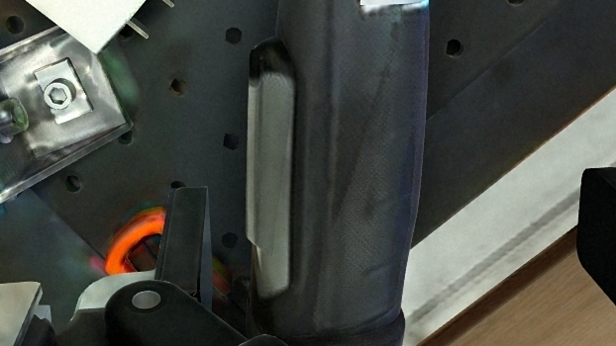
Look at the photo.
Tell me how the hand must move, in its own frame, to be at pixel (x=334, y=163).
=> 0.5 cm left, 1.0 cm down, 4.4 cm forward
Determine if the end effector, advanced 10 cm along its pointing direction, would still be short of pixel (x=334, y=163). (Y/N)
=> N
